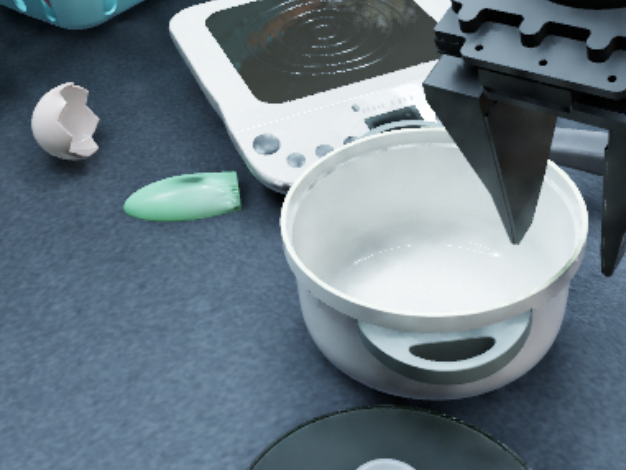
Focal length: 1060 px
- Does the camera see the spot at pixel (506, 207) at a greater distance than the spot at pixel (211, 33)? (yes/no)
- No
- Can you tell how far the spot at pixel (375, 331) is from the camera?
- 395 mm
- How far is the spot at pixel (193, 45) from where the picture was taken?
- 593 mm
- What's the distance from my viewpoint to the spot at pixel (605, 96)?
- 309 mm
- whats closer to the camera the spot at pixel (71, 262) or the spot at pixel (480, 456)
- The spot at pixel (480, 456)
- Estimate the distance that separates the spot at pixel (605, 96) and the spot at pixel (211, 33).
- 332 mm
